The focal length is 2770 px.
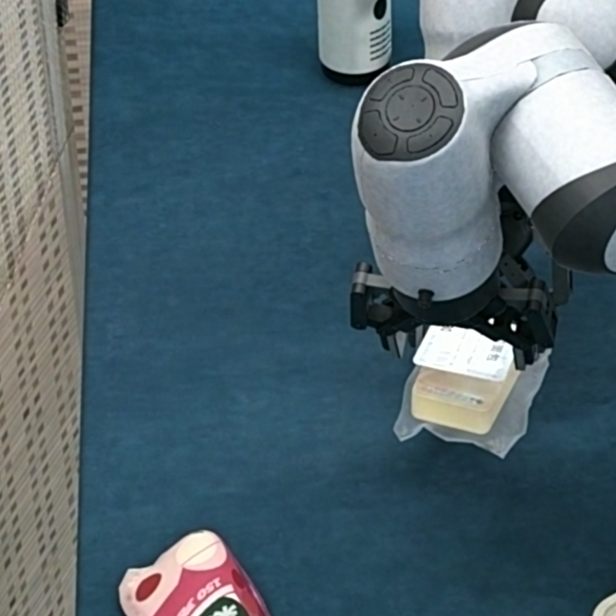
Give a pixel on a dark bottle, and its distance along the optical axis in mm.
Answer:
(342, 5), 2448 mm

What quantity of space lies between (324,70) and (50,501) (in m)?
0.500

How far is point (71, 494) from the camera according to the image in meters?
2.700

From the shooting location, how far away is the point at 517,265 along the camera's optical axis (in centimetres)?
207.4

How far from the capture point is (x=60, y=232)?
254.0cm

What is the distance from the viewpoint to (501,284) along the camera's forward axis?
6.345ft

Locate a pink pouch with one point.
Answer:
[178, 614]

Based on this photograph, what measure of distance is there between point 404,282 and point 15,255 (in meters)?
0.682

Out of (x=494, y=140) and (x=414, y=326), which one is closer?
(x=494, y=140)

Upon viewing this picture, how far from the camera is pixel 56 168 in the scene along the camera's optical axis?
2501mm

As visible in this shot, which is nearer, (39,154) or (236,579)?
(236,579)

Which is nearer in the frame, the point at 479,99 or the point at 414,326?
the point at 479,99

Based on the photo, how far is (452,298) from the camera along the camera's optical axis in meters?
1.866

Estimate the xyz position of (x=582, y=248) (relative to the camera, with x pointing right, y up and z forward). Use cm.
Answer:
(17.3, 3.8, 174.3)

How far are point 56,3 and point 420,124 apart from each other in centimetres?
75.5

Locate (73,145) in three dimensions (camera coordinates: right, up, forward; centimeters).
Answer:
(-21.3, 14.8, 251.1)

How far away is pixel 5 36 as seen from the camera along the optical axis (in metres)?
2.342

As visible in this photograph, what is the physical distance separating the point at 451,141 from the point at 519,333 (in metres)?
0.280

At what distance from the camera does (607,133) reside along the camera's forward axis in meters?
1.741
